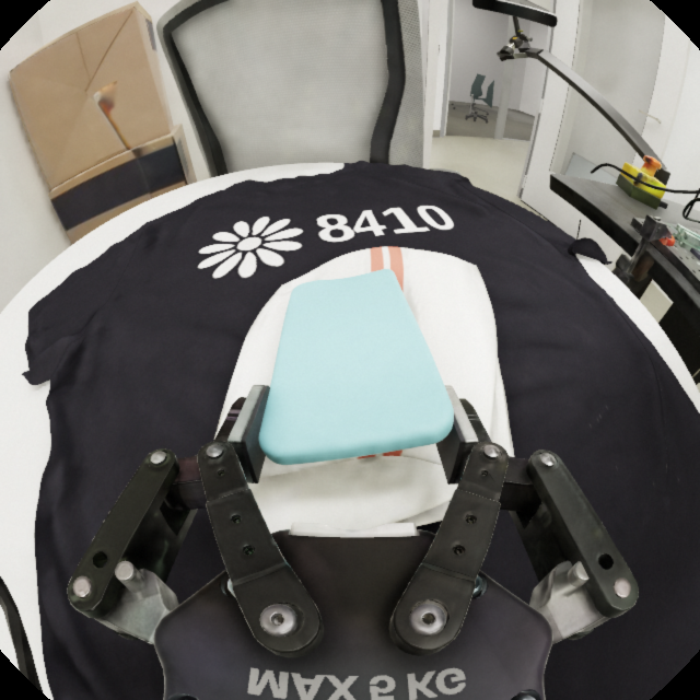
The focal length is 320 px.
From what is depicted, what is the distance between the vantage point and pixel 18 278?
1.865 feet

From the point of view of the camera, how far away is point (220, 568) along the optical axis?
0.405 ft

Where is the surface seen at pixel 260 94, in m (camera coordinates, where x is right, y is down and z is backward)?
(-0.139, -0.397, -0.369)

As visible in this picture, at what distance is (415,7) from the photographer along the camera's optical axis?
0.23 meters

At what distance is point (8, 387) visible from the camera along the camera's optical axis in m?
0.19

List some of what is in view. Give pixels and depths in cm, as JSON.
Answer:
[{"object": "tall cardboard box", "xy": [100, 96], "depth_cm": 57.7}, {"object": "teal phone", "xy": [326, 391], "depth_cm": 12.1}]

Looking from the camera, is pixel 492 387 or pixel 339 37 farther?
pixel 339 37

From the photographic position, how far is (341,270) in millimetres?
212

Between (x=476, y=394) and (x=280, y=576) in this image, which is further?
(x=476, y=394)

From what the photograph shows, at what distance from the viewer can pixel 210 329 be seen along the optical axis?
21.9 centimetres

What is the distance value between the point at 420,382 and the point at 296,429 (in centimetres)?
4.8

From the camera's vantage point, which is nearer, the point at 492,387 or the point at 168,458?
the point at 168,458

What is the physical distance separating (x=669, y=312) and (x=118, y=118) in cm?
152.3

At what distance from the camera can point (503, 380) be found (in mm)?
187

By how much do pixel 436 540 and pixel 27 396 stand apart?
35.1 cm

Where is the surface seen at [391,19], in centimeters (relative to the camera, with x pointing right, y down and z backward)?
(5.2, -42.3, -24.5)

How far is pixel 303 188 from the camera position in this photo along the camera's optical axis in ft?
1.24
